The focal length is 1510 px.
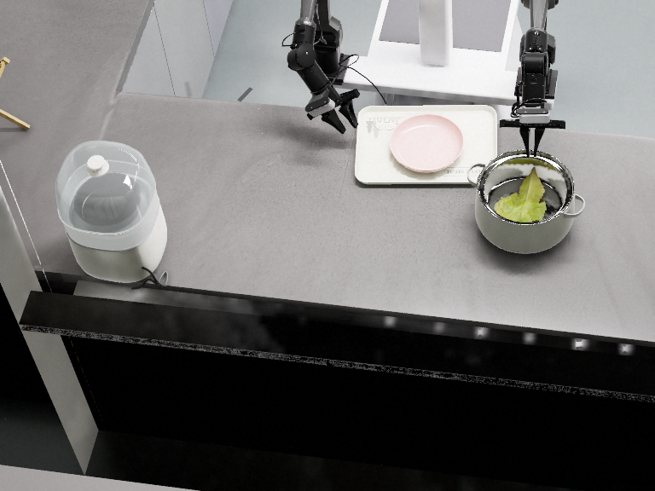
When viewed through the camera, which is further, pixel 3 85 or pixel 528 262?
pixel 3 85

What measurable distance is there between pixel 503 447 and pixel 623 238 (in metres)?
0.751

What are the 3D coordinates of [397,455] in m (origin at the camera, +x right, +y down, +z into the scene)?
(0.204, 0.609, 4.376)

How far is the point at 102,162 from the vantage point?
3.617 m

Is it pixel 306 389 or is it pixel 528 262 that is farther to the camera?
pixel 306 389

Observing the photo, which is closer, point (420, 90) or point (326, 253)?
point (326, 253)

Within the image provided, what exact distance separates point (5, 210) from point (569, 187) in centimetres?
139.5

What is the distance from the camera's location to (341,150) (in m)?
4.077

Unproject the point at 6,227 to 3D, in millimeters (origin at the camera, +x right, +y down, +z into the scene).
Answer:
(-786, -45, 3698)

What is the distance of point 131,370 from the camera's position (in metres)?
4.252

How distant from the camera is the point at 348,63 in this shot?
4.369 m

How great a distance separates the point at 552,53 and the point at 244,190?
0.919 meters

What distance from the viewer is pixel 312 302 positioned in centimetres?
378.9

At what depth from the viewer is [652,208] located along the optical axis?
388.2 centimetres

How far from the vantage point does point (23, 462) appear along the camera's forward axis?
4.543 metres

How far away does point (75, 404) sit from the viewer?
4.350 meters

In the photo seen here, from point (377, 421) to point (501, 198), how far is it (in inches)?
30.64
